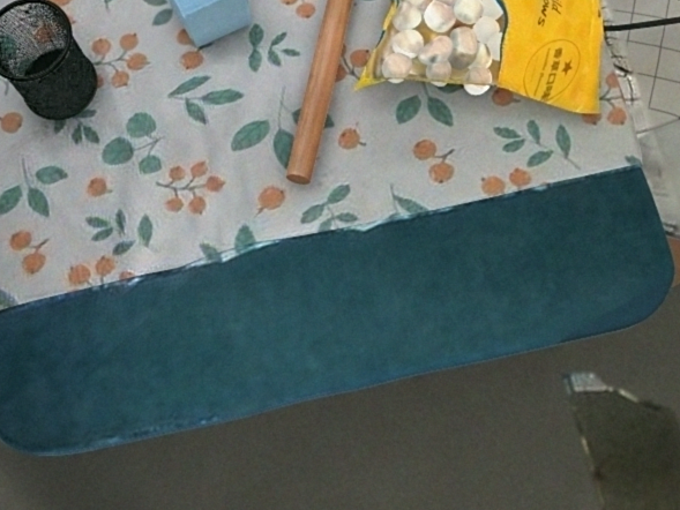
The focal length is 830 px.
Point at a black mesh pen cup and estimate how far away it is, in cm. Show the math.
Location: (47, 90)
Edges: (0, 10), (88, 104)
Apparent size = √((88 − 0)² + (104 − 10)²) = 129 px
True size ≈ 12.8 cm
Depth = focal length × true size ÷ apparent size = 830 × 12.8 ÷ 129 = 82.4 cm
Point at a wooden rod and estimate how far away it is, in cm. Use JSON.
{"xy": [297, 174], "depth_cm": 83.0}
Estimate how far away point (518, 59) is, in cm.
81.2
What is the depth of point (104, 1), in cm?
92.7
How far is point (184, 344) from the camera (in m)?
0.83
